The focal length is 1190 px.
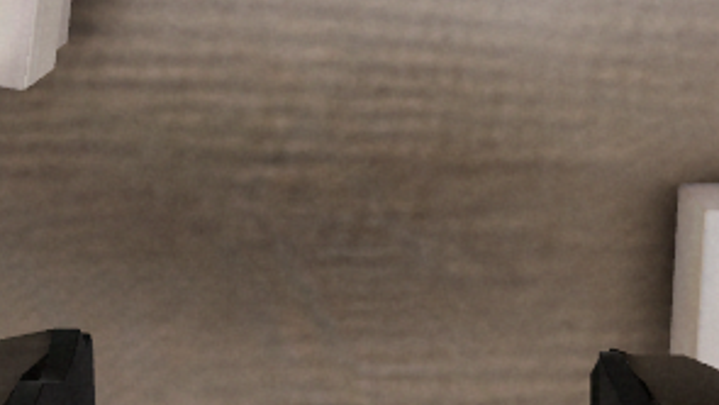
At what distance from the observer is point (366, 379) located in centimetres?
19.3

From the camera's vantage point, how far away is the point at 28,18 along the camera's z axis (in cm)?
14.6

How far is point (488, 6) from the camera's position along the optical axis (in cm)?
17.6

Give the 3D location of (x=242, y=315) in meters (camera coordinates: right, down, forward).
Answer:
(-0.019, 0.018, 0.190)

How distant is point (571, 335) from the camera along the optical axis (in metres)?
0.191

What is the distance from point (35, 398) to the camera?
0.105 m

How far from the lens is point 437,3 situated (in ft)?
0.578

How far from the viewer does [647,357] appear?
0.124 metres

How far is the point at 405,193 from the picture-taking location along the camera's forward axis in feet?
0.605

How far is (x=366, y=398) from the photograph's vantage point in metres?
0.194
